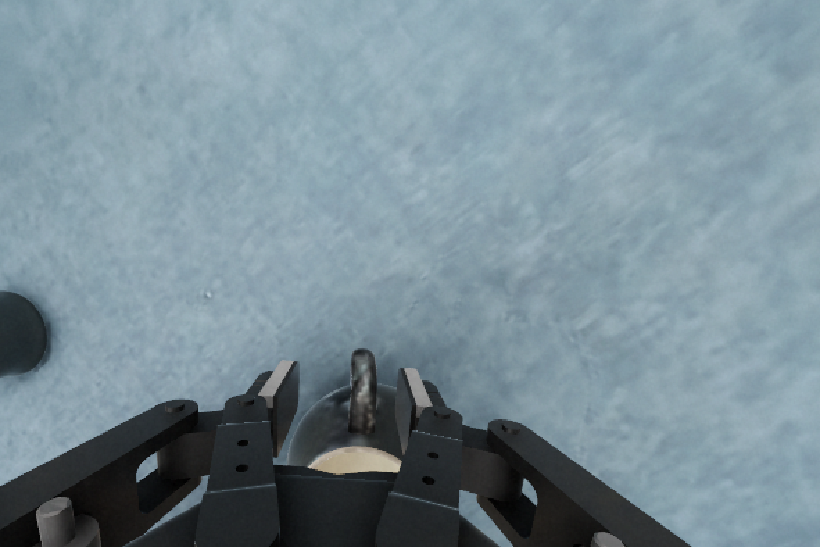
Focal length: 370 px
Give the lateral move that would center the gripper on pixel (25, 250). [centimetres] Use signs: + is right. -21.6
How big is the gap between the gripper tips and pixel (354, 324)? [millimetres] 80
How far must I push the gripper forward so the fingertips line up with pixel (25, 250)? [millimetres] 105
